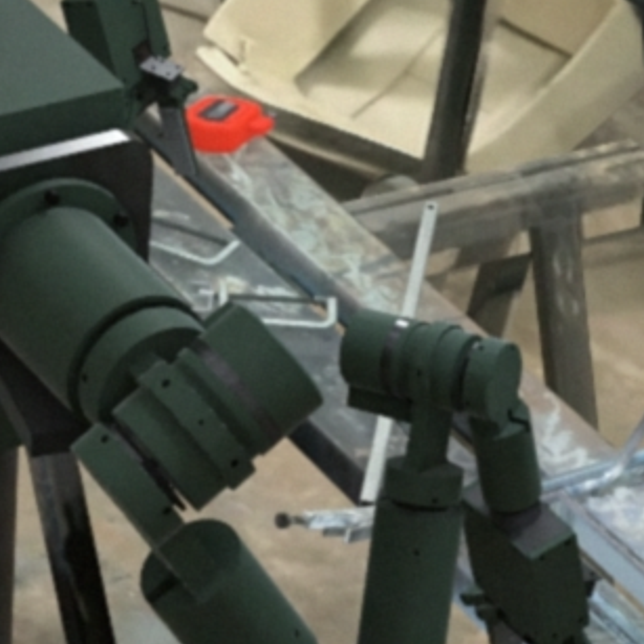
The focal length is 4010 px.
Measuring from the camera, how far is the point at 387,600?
2769 mm

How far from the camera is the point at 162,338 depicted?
2663 millimetres

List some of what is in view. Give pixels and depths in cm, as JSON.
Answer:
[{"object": "red tape measure", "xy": [217, 131], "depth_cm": 384.6}]

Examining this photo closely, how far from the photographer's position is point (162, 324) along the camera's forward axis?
8.744 ft

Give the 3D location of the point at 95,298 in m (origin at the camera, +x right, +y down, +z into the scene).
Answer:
(-0.152, -0.015, 2.687)

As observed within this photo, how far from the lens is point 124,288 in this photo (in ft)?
8.828

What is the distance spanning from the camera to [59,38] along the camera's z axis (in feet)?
9.408

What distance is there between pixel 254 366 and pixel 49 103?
0.288 m

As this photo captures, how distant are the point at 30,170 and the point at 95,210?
63 millimetres

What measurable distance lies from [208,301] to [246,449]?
39.44 inches

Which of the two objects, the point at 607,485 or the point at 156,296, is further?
the point at 607,485

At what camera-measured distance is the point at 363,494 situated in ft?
11.055

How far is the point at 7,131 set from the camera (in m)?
2.779

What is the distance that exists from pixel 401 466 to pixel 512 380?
97 mm

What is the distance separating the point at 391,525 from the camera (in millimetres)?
2760

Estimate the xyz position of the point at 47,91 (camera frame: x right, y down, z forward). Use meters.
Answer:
(-0.192, -0.161, 2.802)

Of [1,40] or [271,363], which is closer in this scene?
[271,363]

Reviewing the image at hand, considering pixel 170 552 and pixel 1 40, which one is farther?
pixel 1 40
